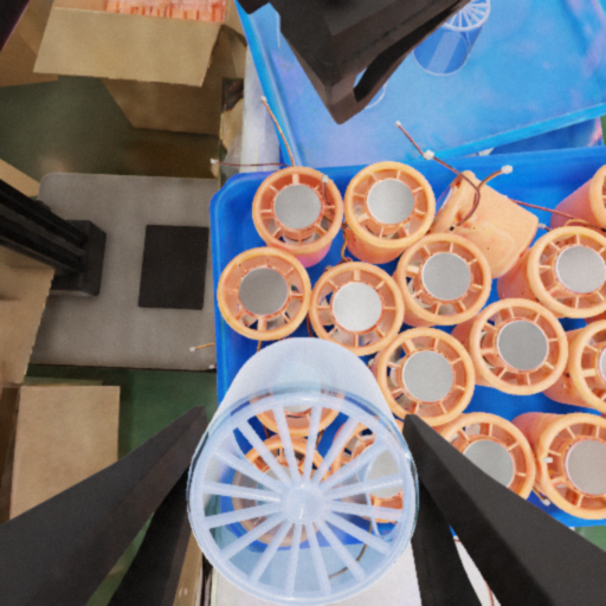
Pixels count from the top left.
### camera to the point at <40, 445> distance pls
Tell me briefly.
Maybe 821 mm.

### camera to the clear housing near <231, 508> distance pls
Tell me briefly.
Maybe 122 mm.

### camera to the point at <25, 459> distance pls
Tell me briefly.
Maybe 805 mm.

